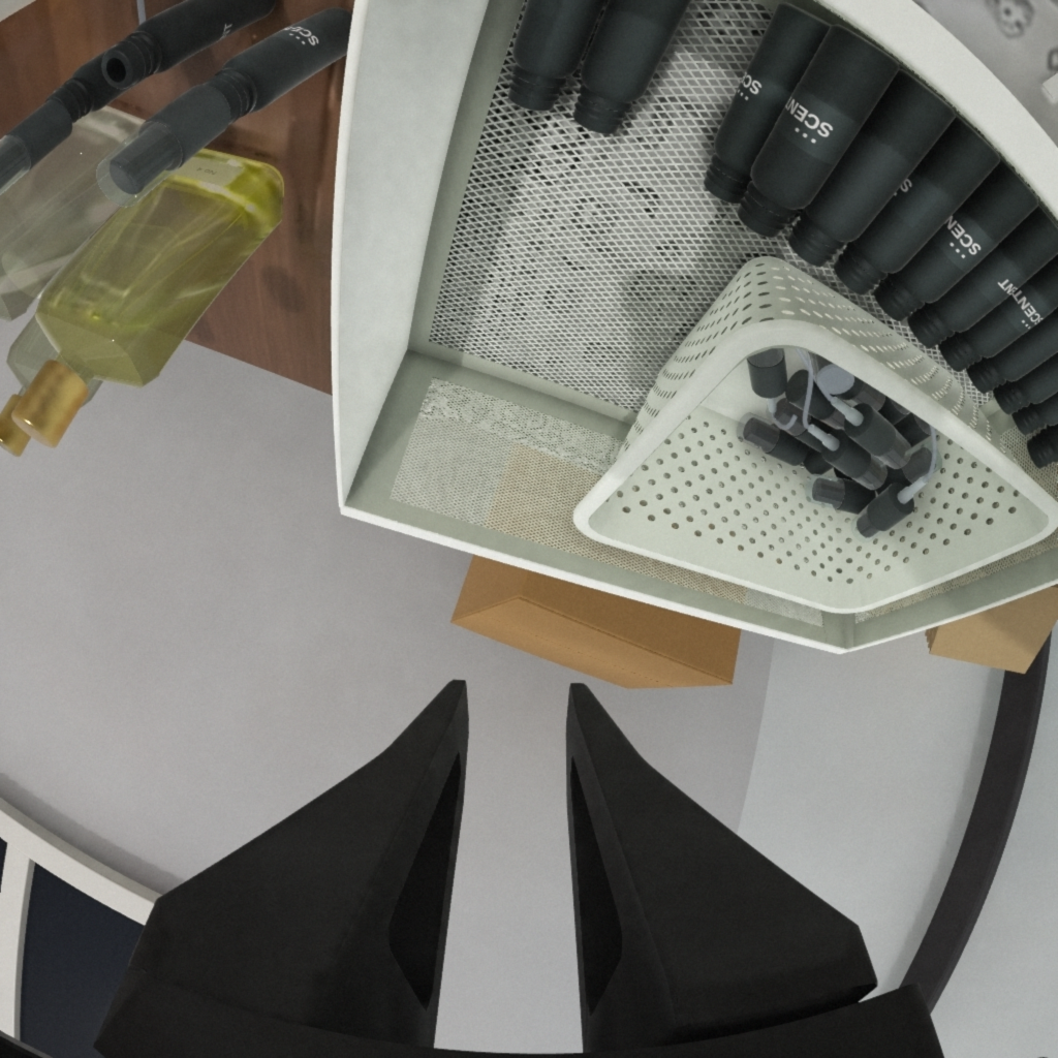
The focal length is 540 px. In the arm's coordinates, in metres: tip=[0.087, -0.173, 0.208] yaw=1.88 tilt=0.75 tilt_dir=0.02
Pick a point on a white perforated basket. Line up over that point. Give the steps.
White perforated basket: pixel (719, 365)
Spot straight below the gripper: (659, 184)
Gap right in the picture ≈ 0.031 m
Gap up in the picture ≈ -0.008 m
Picture right, in the arm's axes = (cos(yaw), sin(yaw)) = (cos(1.88), sin(1.88)) = (-0.304, 0.953)
Picture up, in the arm's axes = (-sin(yaw), cos(yaw)) = (-0.953, -0.304)
Move = gap right · picture right + gap up · picture up = 0.031 · (-0.304, 0.953) + (-0.008) · (-0.953, -0.304) = (-0.002, 0.032) m
New position = tip + move = (0.087, -0.173) + (-0.002, 0.032) = (0.085, -0.141) m
Length of the move = √((-0.002)² + 0.032²) = 0.032 m
Lined up to begin with (within 0.02 m)? 0.032 ≥ 0.02, so no
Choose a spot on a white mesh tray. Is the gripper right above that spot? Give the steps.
White mesh tray: pixel (385, 166)
Spot straight below the gripper: (659, 184)
Gap right in the picture ≈ -0.072 m
Gap up in the picture ≈ 0.041 m
Picture right, in the arm's axes = (cos(yaw), sin(yaw)) = (cos(1.88), sin(1.88)) = (-0.304, 0.953)
Picture up, in the arm's axes = (-sin(yaw), cos(yaw)) = (-0.953, -0.304)
Move = gap right · picture right + gap up · picture up = -0.072 · (-0.304, 0.953) + 0.041 · (-0.953, -0.304) = (-0.017, -0.081) m
New position = tip + move = (0.087, -0.173) + (-0.017, -0.081) = (0.070, -0.254) m
Length of the move = √((-0.017)² + (-0.081)²) = 0.083 m
Lined up (within 0.02 m)? 0.083 ≥ 0.02, so no
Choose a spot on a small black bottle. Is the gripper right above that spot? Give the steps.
Small black bottle: pixel (185, 32)
Spot straight below the gripper: (659, 184)
Gap right in the picture ≈ -0.162 m
Gap up in the picture ≈ 0.087 m
Picture right, in the arm's axes = (cos(yaw), sin(yaw)) = (cos(1.88), sin(1.88)) = (-0.304, 0.953)
Picture up, in the arm's axes = (-sin(yaw), cos(yaw)) = (-0.953, -0.304)
Move = gap right · picture right + gap up · picture up = -0.162 · (-0.304, 0.953) + 0.087 · (-0.953, -0.304) = (-0.034, -0.181) m
New position = tip + move = (0.087, -0.173) + (-0.034, -0.181) = (0.053, -0.354) m
Length of the move = √((-0.034)² + (-0.181)²) = 0.184 m
Lined up (within 0.02 m)? 0.184 ≥ 0.02, so no
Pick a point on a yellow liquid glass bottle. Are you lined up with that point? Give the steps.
Yellow liquid glass bottle: pixel (150, 269)
Spot straight below the gripper: (659, 184)
Gap right in the picture ≈ -0.200 m
Gap up in the picture ≈ -0.003 m
Picture right, in the arm's axes = (cos(yaw), sin(yaw)) = (cos(1.88), sin(1.88)) = (-0.304, 0.953)
Picture up, in the arm's axes = (-sin(yaw), cos(yaw)) = (-0.953, -0.304)
Move = gap right · picture right + gap up · picture up = -0.200 · (-0.304, 0.953) + (-0.003) · (-0.953, -0.304) = (0.064, -0.190) m
New position = tip + move = (0.087, -0.173) + (0.064, -0.190) = (0.151, -0.363) m
Length of the move = √(0.064² + (-0.190)²) = 0.200 m
Lined up (within 0.02 m)? 0.200 ≥ 0.02, so no
